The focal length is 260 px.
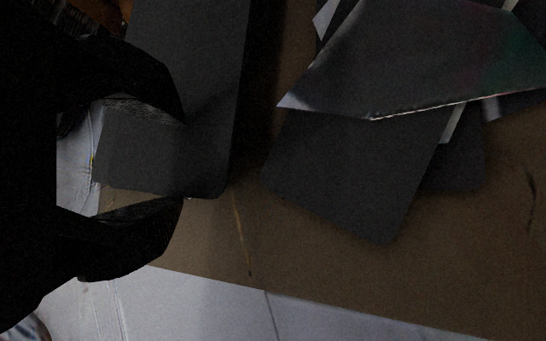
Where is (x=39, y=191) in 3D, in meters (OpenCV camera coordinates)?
(-0.060, 0.005, 0.067)

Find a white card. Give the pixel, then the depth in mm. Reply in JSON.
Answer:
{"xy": [322, 25], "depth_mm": 231}

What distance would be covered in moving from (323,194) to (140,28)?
215 millimetres

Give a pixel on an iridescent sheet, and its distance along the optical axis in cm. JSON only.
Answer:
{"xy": [447, 60], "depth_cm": 18.4}

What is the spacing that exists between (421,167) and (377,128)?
4.1cm

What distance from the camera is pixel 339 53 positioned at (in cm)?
21.5

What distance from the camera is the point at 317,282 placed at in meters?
0.212

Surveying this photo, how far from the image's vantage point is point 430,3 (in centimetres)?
19.4

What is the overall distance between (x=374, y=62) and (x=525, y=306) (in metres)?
0.190

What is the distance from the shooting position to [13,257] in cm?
6.2

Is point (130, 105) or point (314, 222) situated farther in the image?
point (314, 222)

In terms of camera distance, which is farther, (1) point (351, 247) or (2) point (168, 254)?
(2) point (168, 254)

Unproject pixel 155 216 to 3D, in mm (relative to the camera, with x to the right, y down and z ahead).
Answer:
(-64, 25, 145)

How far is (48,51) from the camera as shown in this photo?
0.225ft

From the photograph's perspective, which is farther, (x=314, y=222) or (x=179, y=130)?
(x=314, y=222)

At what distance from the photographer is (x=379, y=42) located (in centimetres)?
20.4

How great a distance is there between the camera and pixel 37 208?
67 mm

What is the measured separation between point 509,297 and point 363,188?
111mm

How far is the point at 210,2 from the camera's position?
20.7 centimetres

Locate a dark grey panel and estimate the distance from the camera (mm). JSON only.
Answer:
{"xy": [301, 160], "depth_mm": 215}
